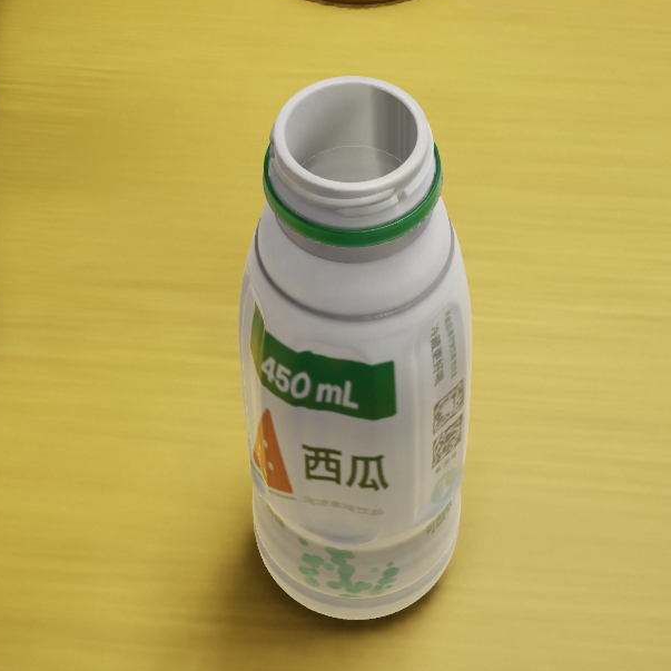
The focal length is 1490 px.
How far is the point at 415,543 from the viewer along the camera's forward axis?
44.3 centimetres

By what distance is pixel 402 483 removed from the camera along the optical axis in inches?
15.93

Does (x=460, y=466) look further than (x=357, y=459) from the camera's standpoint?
Yes

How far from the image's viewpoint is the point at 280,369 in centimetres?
37.2

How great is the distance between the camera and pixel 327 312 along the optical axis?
0.353m

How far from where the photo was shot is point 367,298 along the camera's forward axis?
1.143ft

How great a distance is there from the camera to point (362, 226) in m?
0.333

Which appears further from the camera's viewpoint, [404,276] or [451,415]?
[451,415]

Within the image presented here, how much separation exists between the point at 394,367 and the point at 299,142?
59mm

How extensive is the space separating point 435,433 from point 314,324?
63 millimetres

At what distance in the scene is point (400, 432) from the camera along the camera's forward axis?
1.259 ft

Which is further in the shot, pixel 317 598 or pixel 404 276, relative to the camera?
pixel 317 598

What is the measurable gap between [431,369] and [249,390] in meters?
0.058

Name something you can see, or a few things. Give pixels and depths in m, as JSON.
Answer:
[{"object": "white bottle", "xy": [333, 431], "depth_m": 0.384}]

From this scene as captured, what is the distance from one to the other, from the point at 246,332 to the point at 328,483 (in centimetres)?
5.0

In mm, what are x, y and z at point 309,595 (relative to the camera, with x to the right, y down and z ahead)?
(-8, 81, 463)

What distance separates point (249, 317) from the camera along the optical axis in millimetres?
382

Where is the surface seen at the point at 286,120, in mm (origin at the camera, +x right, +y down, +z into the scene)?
(-11, -49, 337)
